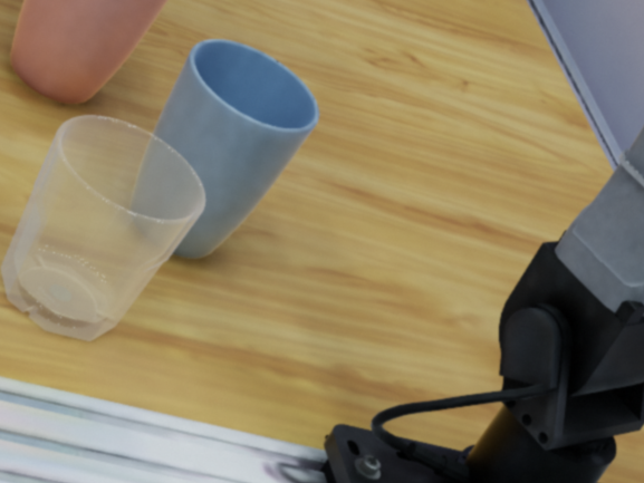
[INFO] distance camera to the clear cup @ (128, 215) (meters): 1.4
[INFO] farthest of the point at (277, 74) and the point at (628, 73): point at (628, 73)
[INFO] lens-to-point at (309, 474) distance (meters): 1.5
